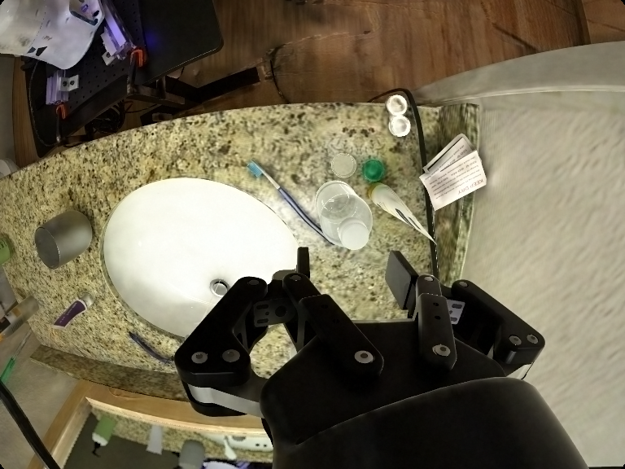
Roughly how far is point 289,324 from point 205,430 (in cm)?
51.0

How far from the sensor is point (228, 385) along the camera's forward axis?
0.225 feet

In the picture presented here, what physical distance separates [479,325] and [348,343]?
0.07 metres

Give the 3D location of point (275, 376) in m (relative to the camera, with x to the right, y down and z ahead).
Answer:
(-0.011, 0.041, 0.069)

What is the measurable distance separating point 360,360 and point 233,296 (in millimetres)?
57

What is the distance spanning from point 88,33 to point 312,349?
653 millimetres

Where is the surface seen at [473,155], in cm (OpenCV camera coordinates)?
(20.6, -10.2, 28.9)

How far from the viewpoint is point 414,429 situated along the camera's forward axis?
0.03 meters

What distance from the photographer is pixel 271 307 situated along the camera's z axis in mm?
113

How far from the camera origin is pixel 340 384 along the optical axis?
0.07 m

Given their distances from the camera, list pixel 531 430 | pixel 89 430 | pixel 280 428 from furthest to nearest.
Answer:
pixel 89 430 > pixel 280 428 > pixel 531 430

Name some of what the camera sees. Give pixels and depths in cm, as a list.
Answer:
- clear plastic bottle (339,205): 27.8 cm
- grey metal cup (66,246): 31.2 cm
- white tube (391,202): 28.7 cm

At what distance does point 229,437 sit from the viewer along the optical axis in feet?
1.33

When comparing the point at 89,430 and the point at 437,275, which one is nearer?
the point at 437,275

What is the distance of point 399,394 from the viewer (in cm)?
6.3

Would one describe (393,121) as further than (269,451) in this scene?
No

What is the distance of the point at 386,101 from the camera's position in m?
0.35

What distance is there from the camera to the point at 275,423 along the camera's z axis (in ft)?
0.18
